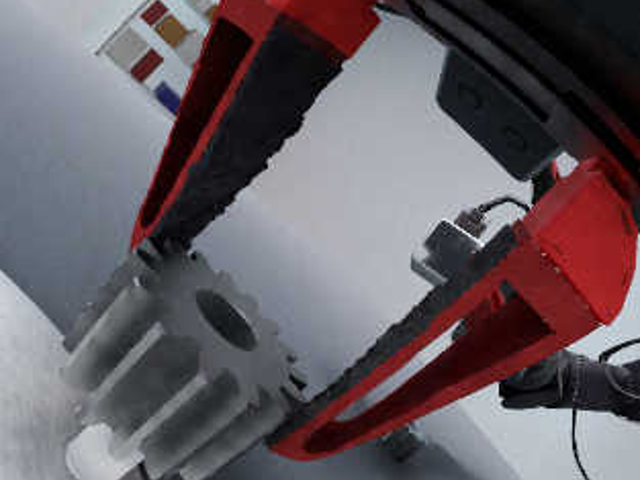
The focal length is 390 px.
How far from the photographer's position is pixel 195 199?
2.82 inches

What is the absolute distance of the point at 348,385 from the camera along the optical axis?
55 mm

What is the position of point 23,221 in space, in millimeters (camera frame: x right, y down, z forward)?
(-123, -7, 131)

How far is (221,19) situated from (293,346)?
271 millimetres

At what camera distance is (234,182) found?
78 millimetres

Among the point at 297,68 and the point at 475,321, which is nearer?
the point at 297,68

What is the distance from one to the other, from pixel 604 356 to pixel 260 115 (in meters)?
0.48

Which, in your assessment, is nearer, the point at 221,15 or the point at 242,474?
the point at 221,15

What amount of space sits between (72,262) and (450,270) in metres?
0.23

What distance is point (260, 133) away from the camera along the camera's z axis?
0.227 ft

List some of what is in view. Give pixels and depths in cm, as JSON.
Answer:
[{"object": "metal gear", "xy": [162, 374], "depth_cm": 5.5}]

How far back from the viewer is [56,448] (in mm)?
70

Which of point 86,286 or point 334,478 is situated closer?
point 86,286

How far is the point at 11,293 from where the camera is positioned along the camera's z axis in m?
0.09

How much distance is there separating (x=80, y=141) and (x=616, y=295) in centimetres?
30.1

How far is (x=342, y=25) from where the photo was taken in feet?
0.20

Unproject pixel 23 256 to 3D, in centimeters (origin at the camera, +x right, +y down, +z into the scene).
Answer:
(-11.1, 0.6, 11.8)

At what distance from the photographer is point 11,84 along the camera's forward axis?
0.643 feet
